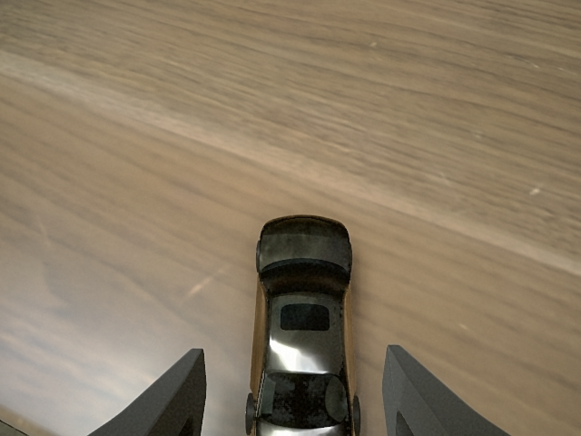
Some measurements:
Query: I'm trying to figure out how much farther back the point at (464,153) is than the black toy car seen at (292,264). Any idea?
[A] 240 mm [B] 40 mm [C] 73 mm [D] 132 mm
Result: B
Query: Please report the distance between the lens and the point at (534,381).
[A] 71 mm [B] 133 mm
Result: B
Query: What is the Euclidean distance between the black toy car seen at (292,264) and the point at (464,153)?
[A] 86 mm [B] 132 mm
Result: A
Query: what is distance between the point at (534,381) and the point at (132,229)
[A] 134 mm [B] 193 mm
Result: A
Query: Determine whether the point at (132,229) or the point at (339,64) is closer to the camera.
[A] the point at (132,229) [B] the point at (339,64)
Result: A
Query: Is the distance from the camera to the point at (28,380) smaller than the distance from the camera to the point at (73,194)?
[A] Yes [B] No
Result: A
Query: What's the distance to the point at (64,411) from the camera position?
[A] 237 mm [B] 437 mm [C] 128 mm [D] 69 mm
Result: C
